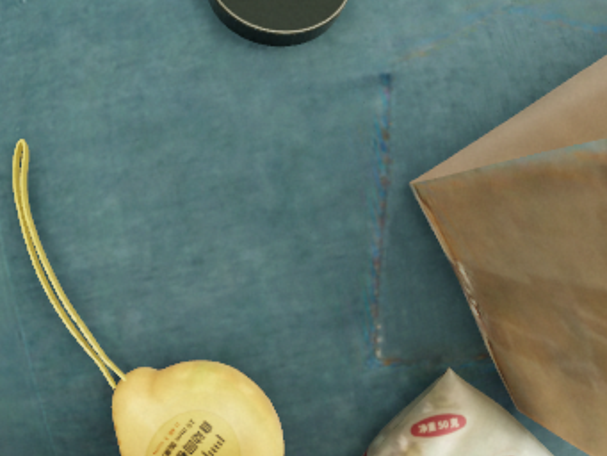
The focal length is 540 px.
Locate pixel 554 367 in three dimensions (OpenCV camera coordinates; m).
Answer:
(0.098, 0.051, 0.190)

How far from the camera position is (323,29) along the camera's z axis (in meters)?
0.23

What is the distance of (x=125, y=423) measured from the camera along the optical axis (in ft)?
0.64

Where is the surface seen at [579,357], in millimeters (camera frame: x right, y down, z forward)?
(96, 42, 168)

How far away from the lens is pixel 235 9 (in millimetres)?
221

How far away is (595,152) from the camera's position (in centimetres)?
11.4

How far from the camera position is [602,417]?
0.17 m

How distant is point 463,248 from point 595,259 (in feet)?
0.28

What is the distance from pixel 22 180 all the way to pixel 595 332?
224 mm

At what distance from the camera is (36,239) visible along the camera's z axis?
0.673ft

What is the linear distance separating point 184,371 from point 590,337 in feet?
0.49

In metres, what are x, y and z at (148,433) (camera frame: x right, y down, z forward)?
(-0.058, 0.080, 0.193)

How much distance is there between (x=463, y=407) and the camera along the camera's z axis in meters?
0.22

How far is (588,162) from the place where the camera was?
0.12 meters

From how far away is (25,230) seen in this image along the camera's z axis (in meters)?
0.20
